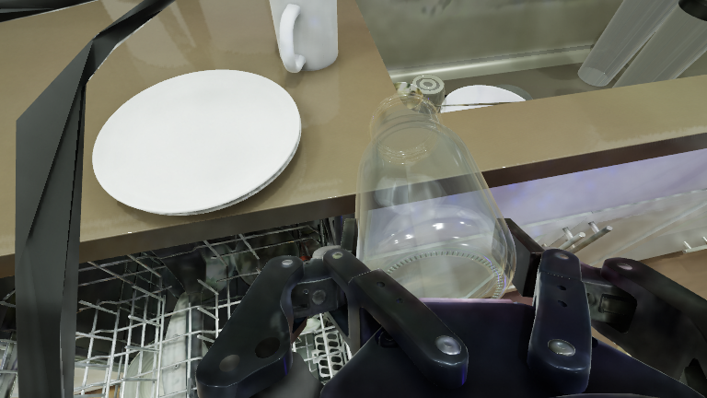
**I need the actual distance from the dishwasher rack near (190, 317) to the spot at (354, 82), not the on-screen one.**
46.4cm

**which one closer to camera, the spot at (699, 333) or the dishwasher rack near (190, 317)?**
The spot at (699, 333)

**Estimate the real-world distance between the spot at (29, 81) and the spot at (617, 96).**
76.3cm

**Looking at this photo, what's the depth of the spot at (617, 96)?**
40.1cm

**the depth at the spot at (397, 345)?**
8.2cm

